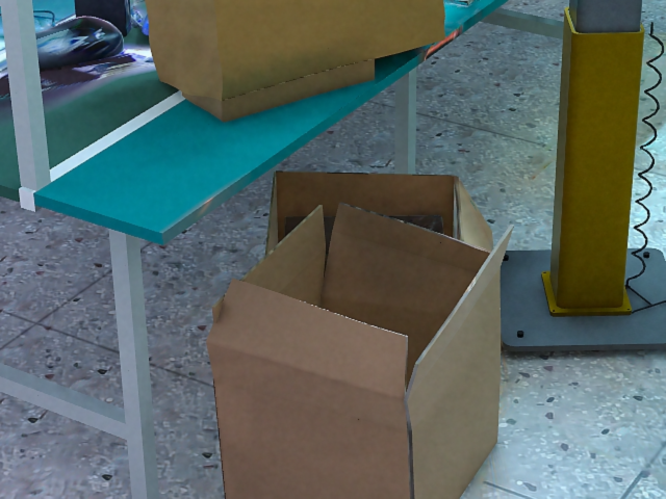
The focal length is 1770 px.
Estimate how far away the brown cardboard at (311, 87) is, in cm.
384.0
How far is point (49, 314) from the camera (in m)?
4.32
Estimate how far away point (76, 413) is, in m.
3.64
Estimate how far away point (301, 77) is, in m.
3.65
